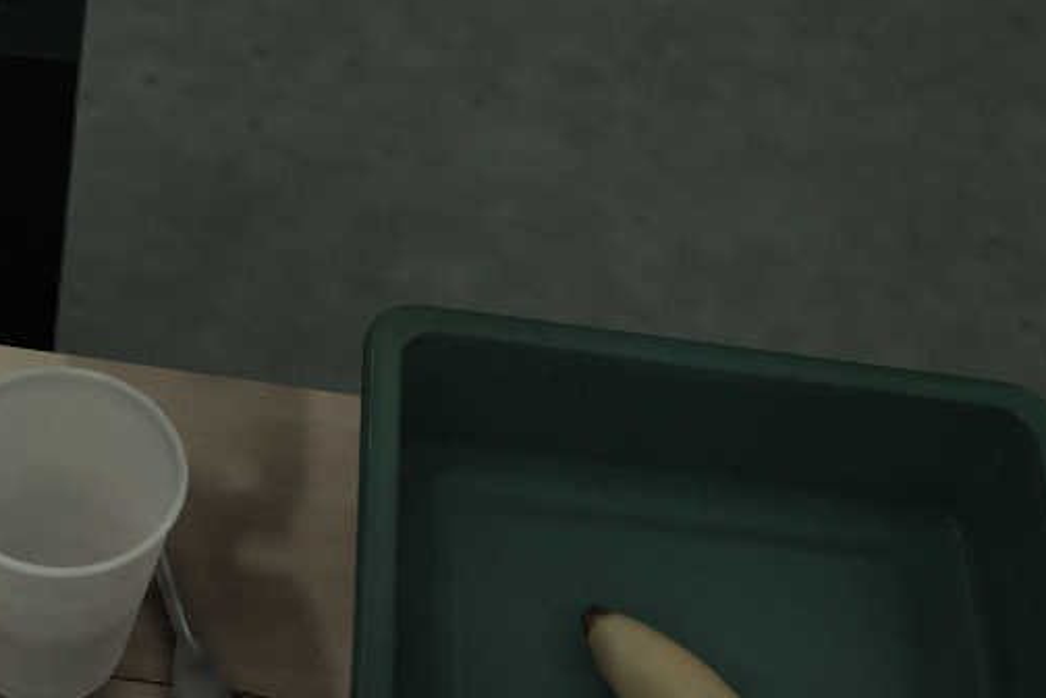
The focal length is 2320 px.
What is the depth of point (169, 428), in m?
0.821
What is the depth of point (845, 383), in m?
0.922
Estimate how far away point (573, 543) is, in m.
0.934
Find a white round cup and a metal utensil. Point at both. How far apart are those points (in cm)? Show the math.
White round cup: at (34, 480), depth ≈ 86.7 cm
Metal utensil: at (202, 672), depth ≈ 87.2 cm
Offset in the image plane ≈ 9.6 cm
Depth offset = 87.2 - 86.7 = 0.5 cm
Straight-line distance = √(offset in the image plane² + depth offset²) = √(9.6² + 0.5²) = 9.6 cm
